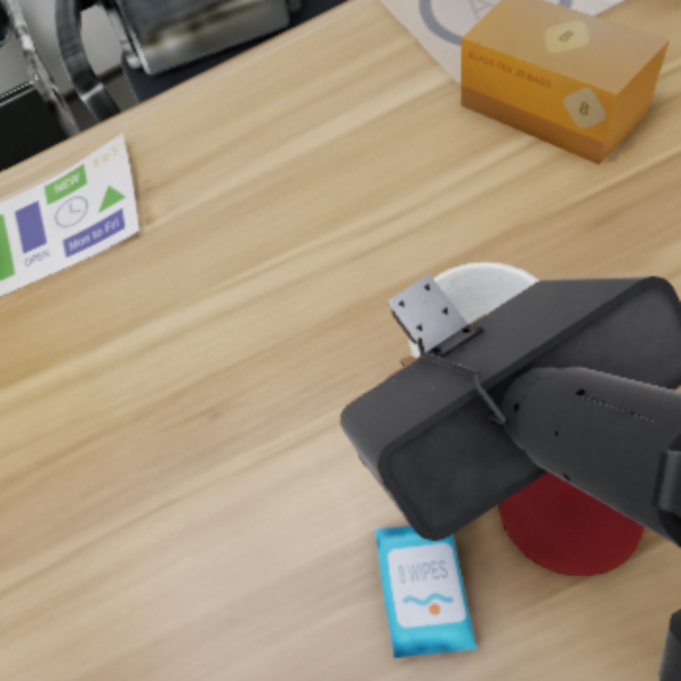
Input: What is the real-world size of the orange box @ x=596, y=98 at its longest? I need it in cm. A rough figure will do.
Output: roughly 17 cm
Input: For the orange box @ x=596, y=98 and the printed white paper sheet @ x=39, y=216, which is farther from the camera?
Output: the printed white paper sheet
